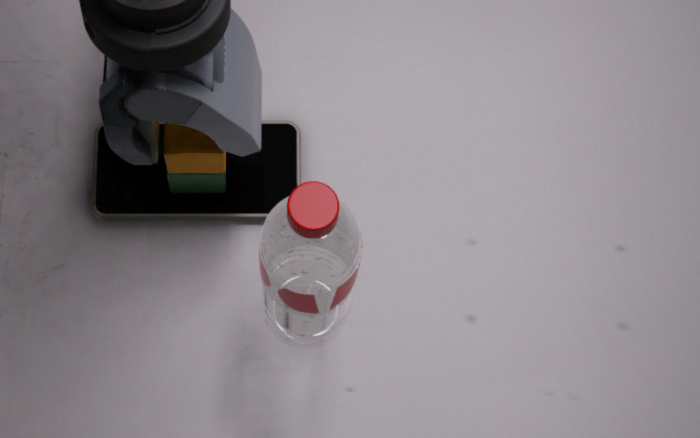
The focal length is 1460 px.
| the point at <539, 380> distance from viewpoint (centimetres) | 104.3 |
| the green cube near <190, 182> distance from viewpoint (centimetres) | 104.2 |
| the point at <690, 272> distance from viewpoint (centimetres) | 107.4 |
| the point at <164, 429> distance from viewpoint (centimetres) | 102.0 |
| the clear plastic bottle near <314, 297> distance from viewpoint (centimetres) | 90.4 |
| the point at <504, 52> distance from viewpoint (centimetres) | 112.4 |
